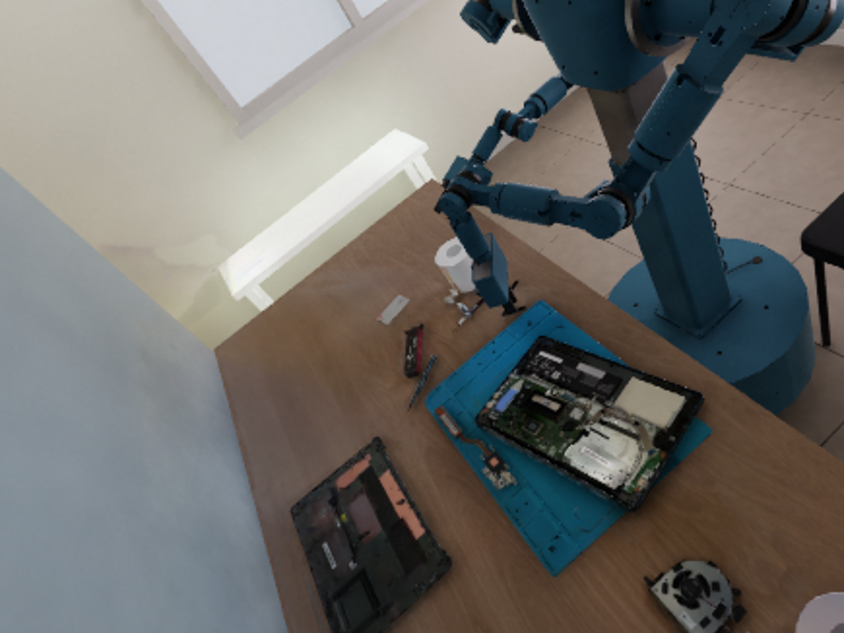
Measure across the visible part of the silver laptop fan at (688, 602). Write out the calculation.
Actual size ~ 9.1 cm
Opposite edges: (671, 618), (721, 574)
Size in the image = sqrt((721 - 671)**2 + (618 - 574)**2) = 67 px
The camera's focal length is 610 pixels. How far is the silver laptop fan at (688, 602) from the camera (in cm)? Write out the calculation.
Depth = focal length * actual size / size in the image = 610 * 9.1 / 67 = 82.9 cm
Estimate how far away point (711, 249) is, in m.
1.55
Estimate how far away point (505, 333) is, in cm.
135.0
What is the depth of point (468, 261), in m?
1.45
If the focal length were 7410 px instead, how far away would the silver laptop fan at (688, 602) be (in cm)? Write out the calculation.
Depth = focal length * actual size / size in the image = 7410 * 9.1 / 67 = 1006.4 cm
